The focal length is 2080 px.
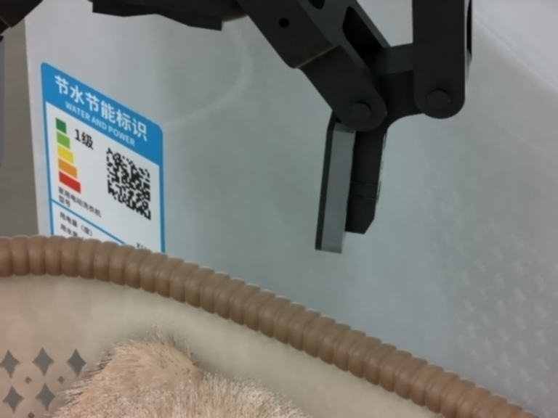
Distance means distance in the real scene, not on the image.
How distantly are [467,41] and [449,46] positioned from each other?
22mm

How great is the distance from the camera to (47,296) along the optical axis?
0.694 m

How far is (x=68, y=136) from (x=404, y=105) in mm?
343

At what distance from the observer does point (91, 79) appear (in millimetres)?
792

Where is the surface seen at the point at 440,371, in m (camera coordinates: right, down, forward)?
(0.050, 0.050, 0.639)

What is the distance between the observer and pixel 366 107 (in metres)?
0.489

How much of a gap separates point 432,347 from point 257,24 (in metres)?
0.266

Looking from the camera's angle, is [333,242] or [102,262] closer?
[333,242]

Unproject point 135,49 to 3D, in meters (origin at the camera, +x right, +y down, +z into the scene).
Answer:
(-0.053, -0.059, 0.765)

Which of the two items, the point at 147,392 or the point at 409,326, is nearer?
the point at 147,392

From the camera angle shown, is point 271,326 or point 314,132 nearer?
point 271,326

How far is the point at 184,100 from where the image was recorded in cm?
75.8

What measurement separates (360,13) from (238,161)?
25.3 cm

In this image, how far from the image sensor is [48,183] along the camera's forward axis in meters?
0.844

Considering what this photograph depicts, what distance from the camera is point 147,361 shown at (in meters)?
0.673

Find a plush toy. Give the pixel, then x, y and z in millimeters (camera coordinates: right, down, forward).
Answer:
[175,377], at (-33, 54, 667)

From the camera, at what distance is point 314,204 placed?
28.80 inches

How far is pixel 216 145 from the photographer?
2.480 ft
